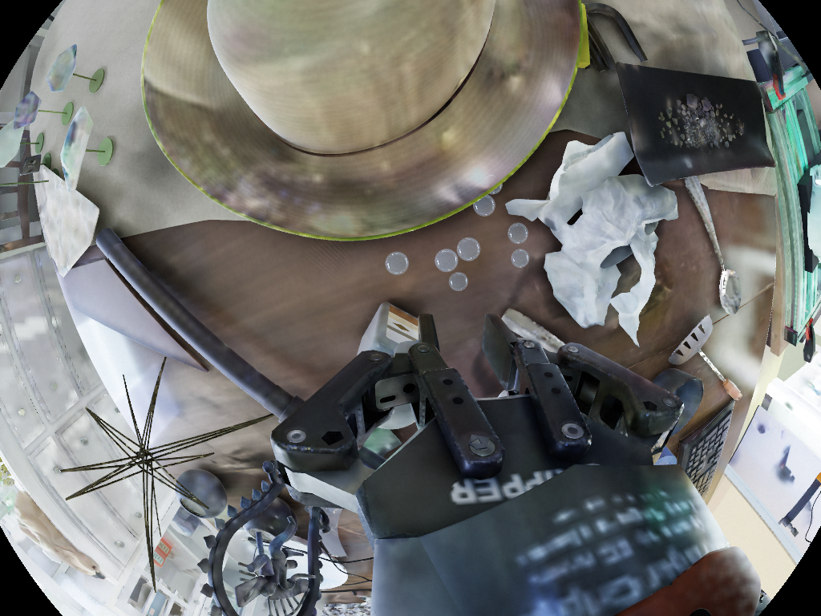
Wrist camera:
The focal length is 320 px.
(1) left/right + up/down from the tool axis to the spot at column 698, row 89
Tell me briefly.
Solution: It needs 275 mm to the right and 221 mm up.
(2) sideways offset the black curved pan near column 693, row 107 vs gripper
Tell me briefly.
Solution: Just about 258 mm to the right.
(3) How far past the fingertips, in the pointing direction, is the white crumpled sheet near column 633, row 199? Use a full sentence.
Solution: The white crumpled sheet near column 633, row 199 is 67 mm ahead.
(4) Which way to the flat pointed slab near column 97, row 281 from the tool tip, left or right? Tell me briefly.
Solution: The flat pointed slab near column 97, row 281? left.
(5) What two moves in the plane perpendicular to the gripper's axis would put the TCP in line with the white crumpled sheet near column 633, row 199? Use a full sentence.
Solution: Move the gripper 162 mm to the right and 82 mm up.
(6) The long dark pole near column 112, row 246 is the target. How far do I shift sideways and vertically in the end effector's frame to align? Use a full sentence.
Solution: Move the gripper 326 mm to the left and 52 mm up.
